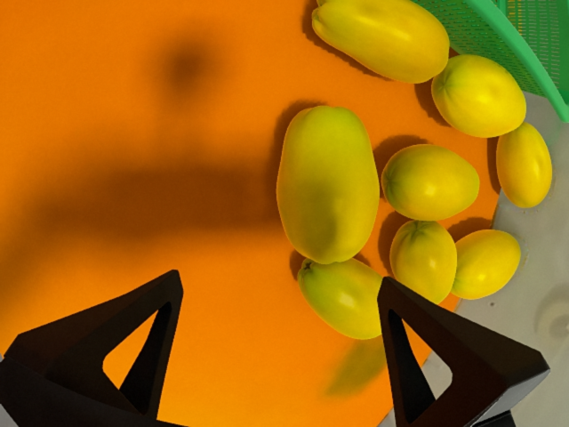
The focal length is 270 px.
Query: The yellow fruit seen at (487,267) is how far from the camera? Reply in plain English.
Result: It's roughly 224 mm from the lens.
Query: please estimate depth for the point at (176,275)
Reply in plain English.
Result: About 109 mm.
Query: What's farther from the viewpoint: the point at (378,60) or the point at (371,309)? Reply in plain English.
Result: The point at (371,309) is deeper.
